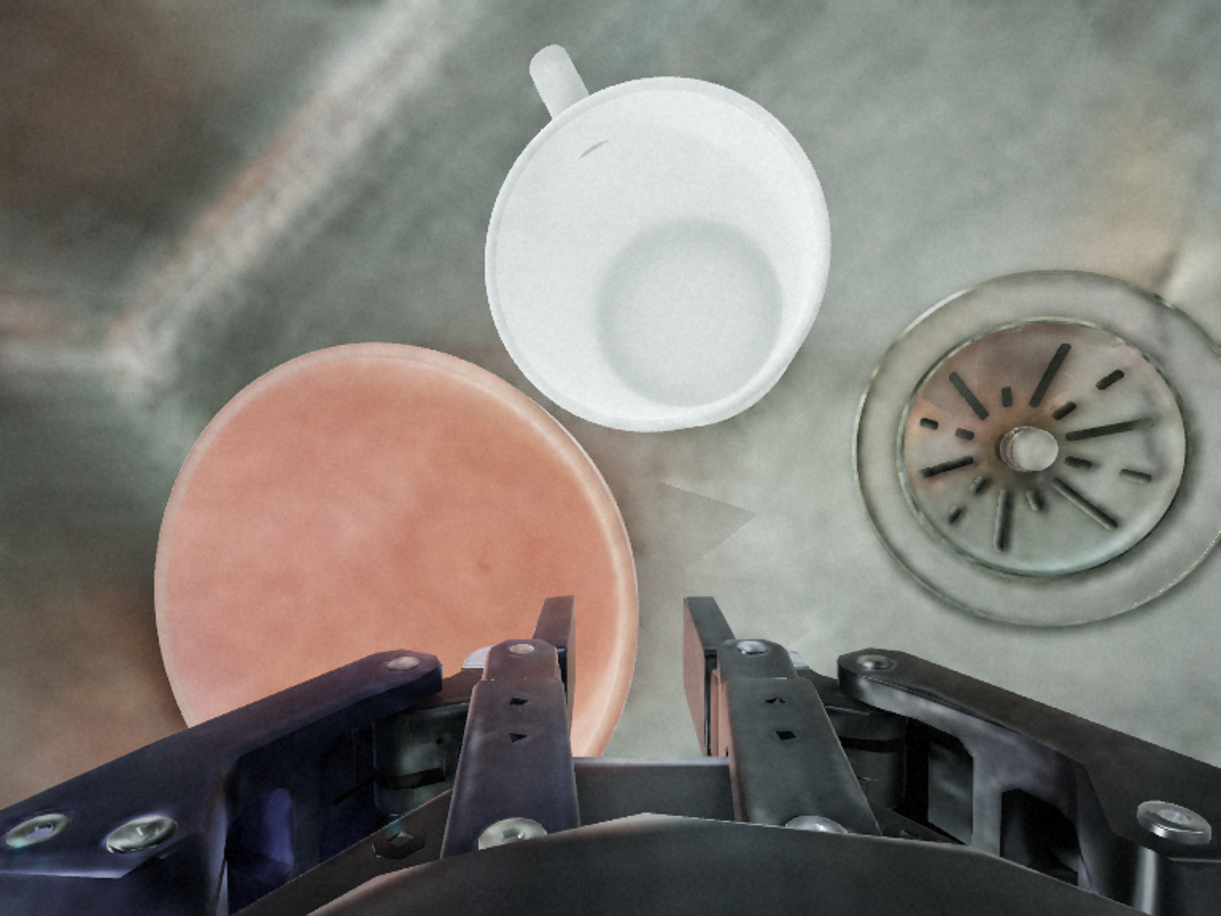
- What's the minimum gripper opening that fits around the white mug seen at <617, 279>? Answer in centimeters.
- For the white mug seen at <617, 279>, the width is 7.8cm.
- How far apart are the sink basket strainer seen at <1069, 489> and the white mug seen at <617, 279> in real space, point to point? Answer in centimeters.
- The Euclidean distance from the sink basket strainer seen at <1069, 489> to the white mug seen at <617, 279> measures 17.3cm.
